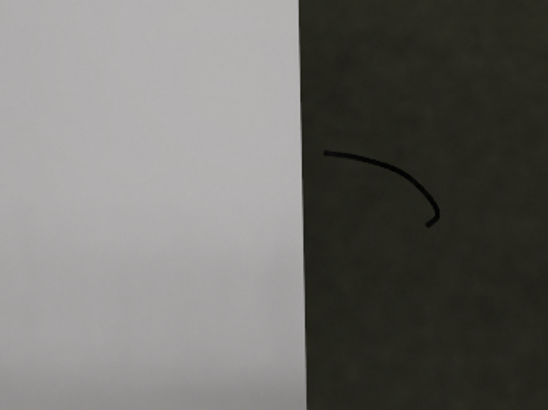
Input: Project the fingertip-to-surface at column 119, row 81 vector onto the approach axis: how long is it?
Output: 7.8 inches
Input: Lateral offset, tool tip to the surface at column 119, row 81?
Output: left: 0.9 inches
